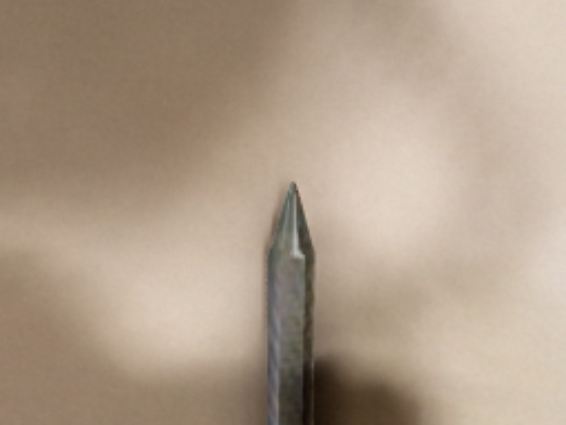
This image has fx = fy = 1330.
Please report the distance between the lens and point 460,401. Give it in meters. 0.247 m
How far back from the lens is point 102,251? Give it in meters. 0.238 m
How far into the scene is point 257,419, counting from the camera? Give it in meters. 0.247 m
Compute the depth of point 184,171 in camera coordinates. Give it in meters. 0.235 m
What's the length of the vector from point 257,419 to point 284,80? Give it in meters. 0.064 m
